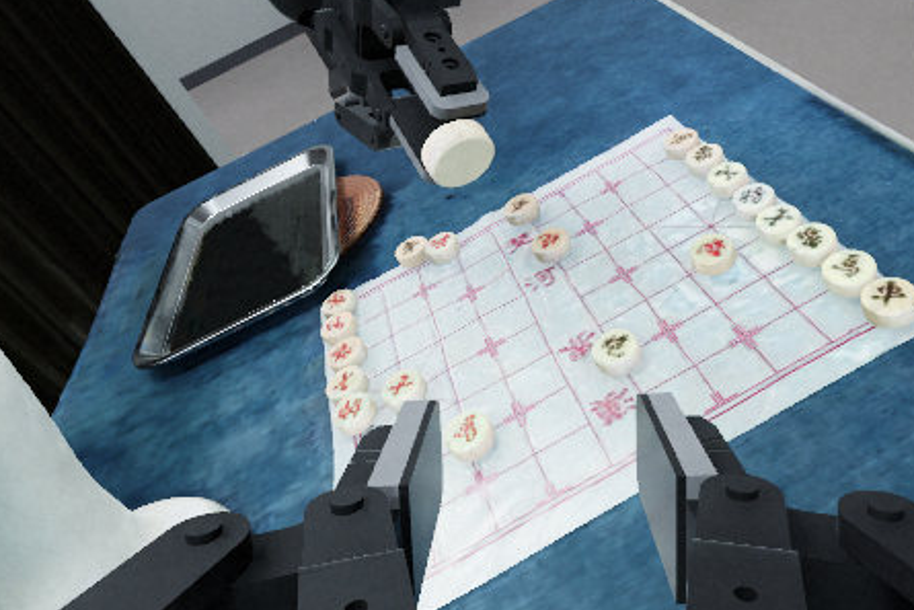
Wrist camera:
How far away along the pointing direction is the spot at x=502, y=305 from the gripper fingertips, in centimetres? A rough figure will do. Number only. 31
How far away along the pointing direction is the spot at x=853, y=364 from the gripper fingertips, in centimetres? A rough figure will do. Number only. 18
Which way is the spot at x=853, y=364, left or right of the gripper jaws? right
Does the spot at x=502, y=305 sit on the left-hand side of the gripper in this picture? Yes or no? yes
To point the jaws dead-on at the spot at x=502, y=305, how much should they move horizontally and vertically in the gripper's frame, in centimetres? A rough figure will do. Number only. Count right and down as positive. [-2, 5]
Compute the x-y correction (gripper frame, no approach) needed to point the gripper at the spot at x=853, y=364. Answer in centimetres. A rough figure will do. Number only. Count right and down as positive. [15, 5]
